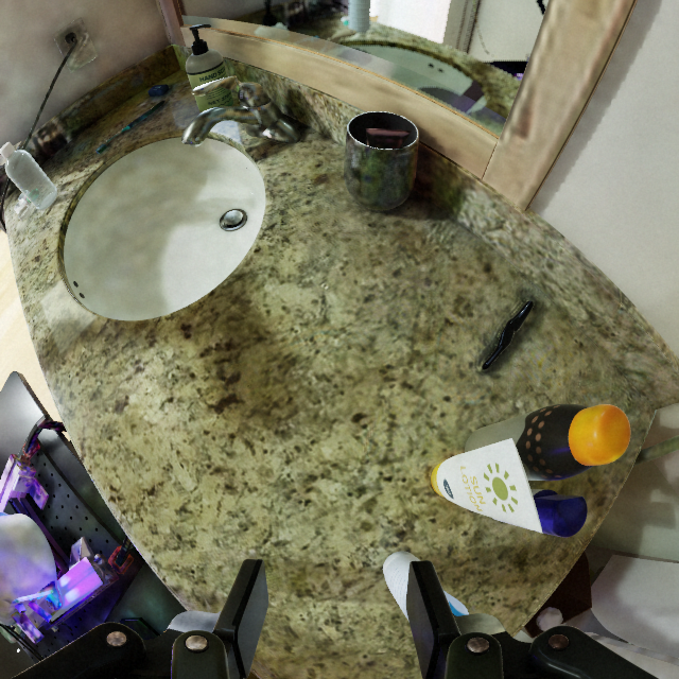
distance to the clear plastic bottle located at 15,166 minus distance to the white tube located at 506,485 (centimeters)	17.3
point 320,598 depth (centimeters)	26.6
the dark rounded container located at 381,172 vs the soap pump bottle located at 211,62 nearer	dark rounded container
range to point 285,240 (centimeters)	40.6
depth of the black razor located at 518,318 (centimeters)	35.4
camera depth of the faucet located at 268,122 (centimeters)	46.3
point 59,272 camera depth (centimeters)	40.3
